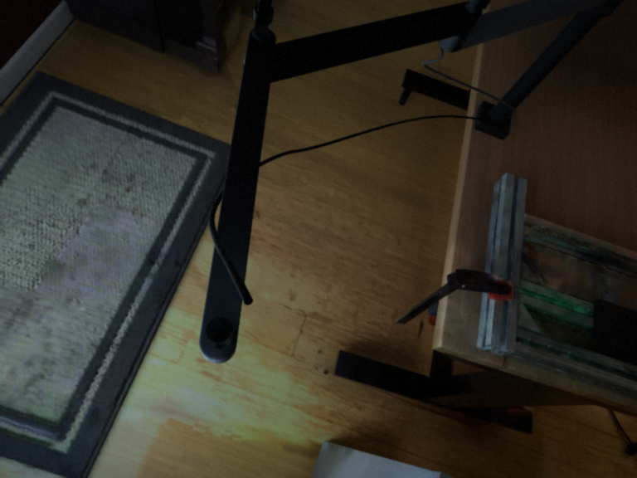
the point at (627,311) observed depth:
65.6 cm
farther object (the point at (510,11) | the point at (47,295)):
the point at (47,295)
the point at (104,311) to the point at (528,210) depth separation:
52.8 cm
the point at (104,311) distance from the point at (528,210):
115.2 cm
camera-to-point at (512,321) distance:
62.0 cm
